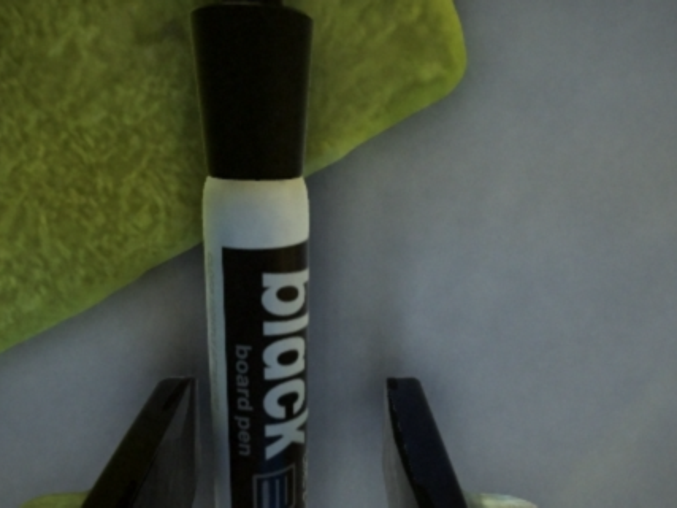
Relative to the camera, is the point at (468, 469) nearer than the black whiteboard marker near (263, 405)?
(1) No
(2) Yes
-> 1
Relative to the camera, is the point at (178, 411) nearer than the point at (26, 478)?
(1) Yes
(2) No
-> 1
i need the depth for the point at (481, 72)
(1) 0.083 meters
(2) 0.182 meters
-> 1
